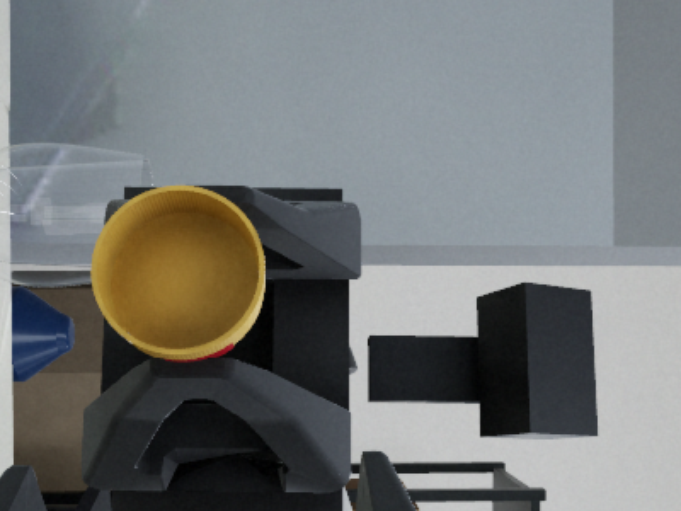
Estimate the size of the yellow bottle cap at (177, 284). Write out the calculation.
Real size ≈ 3.1 cm
Opposite edges: (177, 185), (177, 362)
Size in pixels = 362 − 185 = 177 px
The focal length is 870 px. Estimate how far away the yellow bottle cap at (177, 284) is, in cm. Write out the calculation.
Distance = focal length × real size ÷ size in pixels = 870 × 3.1 ÷ 177 = 15.2 cm
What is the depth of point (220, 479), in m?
0.22
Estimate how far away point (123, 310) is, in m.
0.16
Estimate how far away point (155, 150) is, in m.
0.87
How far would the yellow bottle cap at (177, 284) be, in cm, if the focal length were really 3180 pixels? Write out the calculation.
Distance = focal length × real size ÷ size in pixels = 3180 × 3.1 ÷ 177 = 55.7 cm
